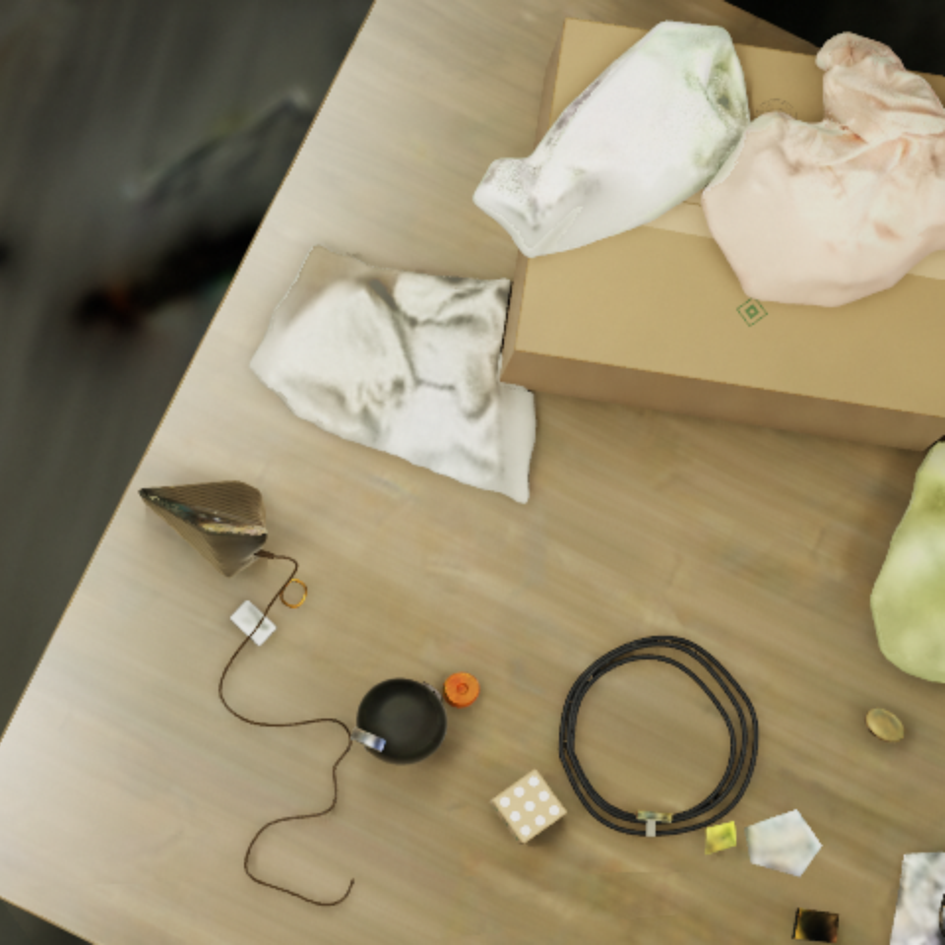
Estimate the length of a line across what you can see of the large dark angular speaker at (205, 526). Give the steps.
True size ≈ 8.5 cm
Edges: (202, 482), (209, 562)
Size in the image = sqrt((209 - 202)^2 + (562 - 482)^2) = 80 px
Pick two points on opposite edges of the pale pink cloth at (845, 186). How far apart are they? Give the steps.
True size ≈ 27.8 cm
Edges: (745, 293), (934, 93)
Size in the image = sqrt((934 - 745)^2 + (293 - 93)^2) = 275 px
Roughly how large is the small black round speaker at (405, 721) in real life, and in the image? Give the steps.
True size ≈ 9.4 cm
Edges: (358, 710), (446, 732)
Size in the image = sqrt((446 - 358)^2 + (732 - 710)^2) = 91 px
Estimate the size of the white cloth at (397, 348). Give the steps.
True size ≈ 29.1 cm
Edges: (277, 304), (533, 399)
Size in the image = sqrt((533 - 277)^2 + (399 - 304)^2) = 273 px
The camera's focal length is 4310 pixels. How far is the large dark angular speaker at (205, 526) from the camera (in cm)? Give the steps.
Depth = focal length * true size / size in the image = 4310 * 8.5 / 80 = 457.9 cm
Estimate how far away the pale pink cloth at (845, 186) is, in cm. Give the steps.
Depth = focal length * true size / size in the image = 4310 * 27.8 / 275 = 435.7 cm
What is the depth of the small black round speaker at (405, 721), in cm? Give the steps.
Depth = focal length * true size / size in the image = 4310 * 9.4 / 91 = 445.2 cm
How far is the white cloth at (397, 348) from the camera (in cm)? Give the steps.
Depth = focal length * true size / size in the image = 4310 * 29.1 / 273 = 459.4 cm
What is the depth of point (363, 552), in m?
4.601
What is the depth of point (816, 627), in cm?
460.2
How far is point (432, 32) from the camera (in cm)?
466.8
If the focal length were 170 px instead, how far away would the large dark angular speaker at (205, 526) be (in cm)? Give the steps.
Depth = focal length * true size / size in the image = 170 * 8.5 / 80 = 18.1 cm
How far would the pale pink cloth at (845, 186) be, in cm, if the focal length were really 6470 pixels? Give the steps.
Depth = focal length * true size / size in the image = 6470 * 27.8 / 275 = 654.1 cm
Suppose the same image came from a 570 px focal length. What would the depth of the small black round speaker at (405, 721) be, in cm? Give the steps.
Depth = focal length * true size / size in the image = 570 * 9.4 / 91 = 58.9 cm
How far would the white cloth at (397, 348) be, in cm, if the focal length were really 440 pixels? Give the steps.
Depth = focal length * true size / size in the image = 440 * 29.1 / 273 = 46.9 cm
